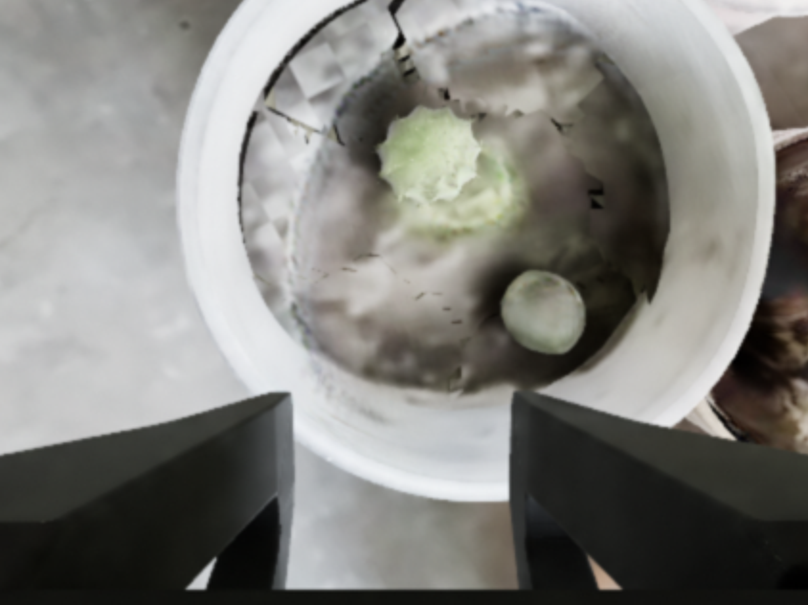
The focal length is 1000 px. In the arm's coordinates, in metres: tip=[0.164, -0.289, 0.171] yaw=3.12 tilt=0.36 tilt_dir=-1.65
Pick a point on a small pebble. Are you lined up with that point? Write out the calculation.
Small pebble: pixel (550, 322)
Where the gripper would land: (392, 379)
Offset right in the image ~ 0.032 m
Offset up in the image ~ 0.012 m
Image right, in the arm's axes = (cos(yaw), sin(yaw)) = (cos(3.12), sin(3.12)) = (-1.000, 0.022)
Image up, in the arm's axes = (-sin(yaw), cos(yaw)) = (-0.022, -1.000)
Move = offset right * image right + offset up * image up = 0.032 * (-1.000, 0.022) + 0.012 * (-0.022, -1.000) = (-0.032, -0.011) m
New position = tip + move = (0.164, -0.289) + (-0.032, -0.011) = (0.132, -0.300) m
Length of the move = sqrt((-0.032)**2 + (-0.011)**2) = 0.034 m
Lined up (within 0.02 m)? 0.034 >= 0.02, so no
